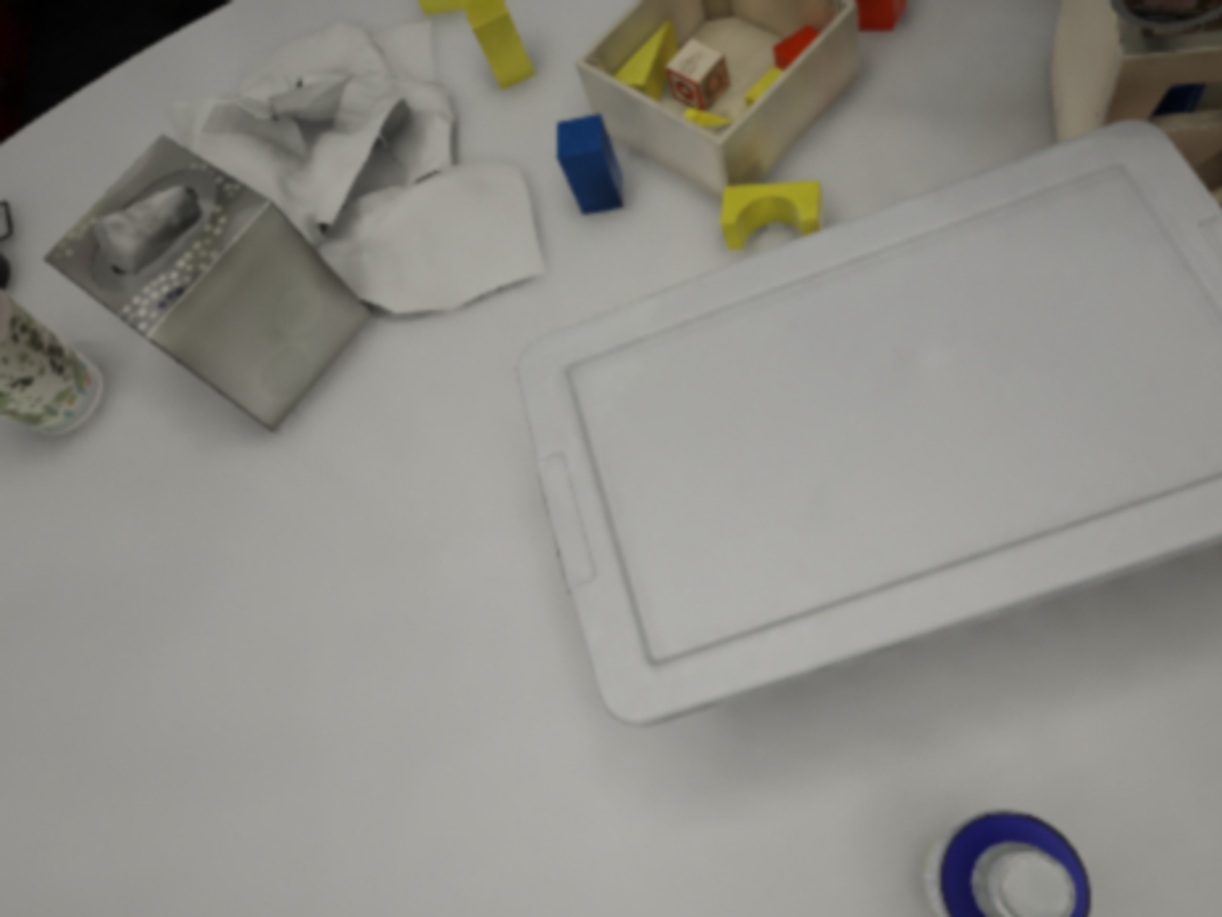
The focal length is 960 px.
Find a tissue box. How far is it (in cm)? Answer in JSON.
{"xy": [240, 329], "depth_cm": 58.7}
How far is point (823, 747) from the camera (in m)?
0.50
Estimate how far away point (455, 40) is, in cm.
76.2
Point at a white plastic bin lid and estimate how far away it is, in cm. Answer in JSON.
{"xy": [745, 508], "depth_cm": 43.0}
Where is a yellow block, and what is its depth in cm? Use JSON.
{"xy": [500, 45], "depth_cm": 69.5}
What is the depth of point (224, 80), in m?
0.81
